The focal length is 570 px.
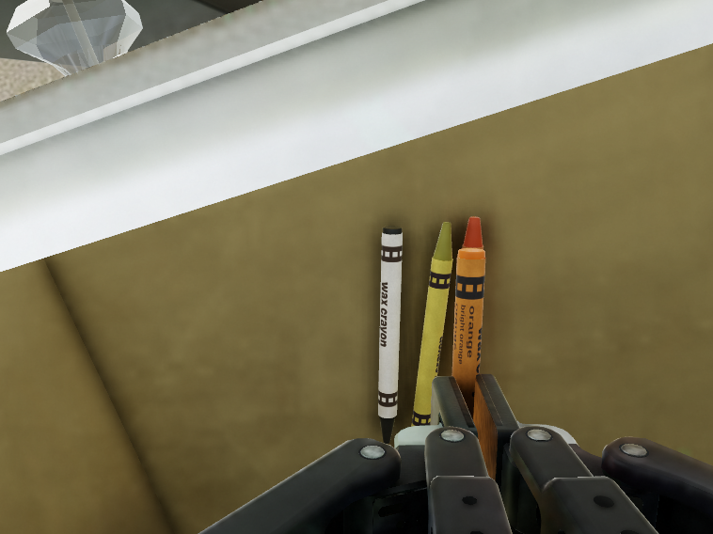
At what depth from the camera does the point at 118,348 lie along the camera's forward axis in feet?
0.815

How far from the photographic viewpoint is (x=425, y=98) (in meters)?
0.086

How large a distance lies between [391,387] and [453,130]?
0.102 metres

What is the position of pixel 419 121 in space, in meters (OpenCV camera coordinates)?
(0.010, -0.022, 0.087)

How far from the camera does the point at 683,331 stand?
0.216 meters

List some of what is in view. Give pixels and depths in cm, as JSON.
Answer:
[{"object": "white wrapped crayon", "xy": [388, 291], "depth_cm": 21.8}, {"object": "orange crayon", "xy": [466, 326], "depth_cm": 15.8}, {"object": "yellow crayon", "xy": [420, 404], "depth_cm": 22.9}]

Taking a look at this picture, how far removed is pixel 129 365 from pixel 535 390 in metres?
0.172

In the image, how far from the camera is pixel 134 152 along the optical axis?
3.72 inches

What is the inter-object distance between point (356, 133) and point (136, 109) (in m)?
0.035

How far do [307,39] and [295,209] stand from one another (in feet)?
0.459

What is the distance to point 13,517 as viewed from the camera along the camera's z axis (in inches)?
7.59

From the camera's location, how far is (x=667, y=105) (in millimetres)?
197

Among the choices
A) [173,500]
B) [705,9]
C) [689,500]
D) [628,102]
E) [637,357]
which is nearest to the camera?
[705,9]

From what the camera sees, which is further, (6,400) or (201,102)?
(6,400)

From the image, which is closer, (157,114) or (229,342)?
(157,114)

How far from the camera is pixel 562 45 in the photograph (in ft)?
0.269

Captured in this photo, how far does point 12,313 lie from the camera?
218mm

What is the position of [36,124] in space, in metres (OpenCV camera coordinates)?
(-0.047, -0.021, 0.086)
